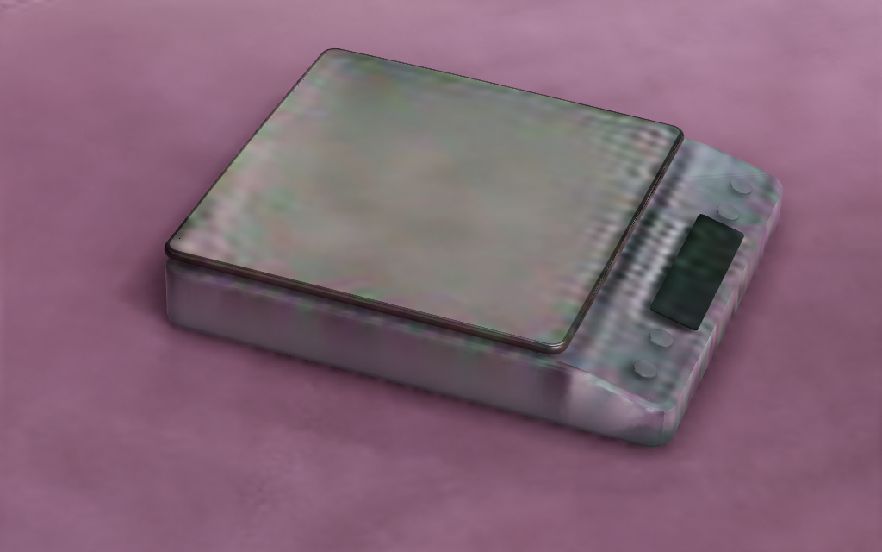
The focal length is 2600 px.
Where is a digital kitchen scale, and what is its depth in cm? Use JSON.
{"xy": [580, 297], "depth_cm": 58.0}
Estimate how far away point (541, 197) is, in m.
0.61
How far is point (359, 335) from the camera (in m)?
0.58
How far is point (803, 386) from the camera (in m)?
0.59
